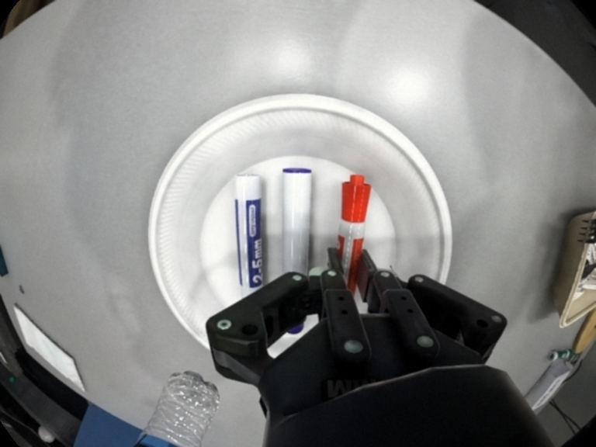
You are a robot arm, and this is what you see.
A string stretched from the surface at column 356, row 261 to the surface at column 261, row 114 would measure 108 mm.
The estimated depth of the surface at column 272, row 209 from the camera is 174 mm.
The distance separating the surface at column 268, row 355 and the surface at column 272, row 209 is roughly 111 mm.
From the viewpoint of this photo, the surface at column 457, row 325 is 103 mm away.
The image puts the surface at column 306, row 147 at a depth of 155 mm.
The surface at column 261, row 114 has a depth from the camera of 133 mm.
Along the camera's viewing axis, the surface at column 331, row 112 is 129 mm out.
